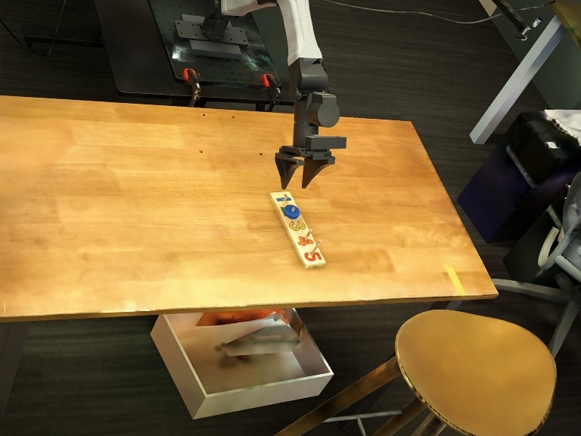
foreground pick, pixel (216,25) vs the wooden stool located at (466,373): The wooden stool located at (466,373)
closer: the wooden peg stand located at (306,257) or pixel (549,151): The wooden peg stand located at (306,257)
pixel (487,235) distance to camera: 11.8 feet
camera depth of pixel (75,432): 8.1 feet
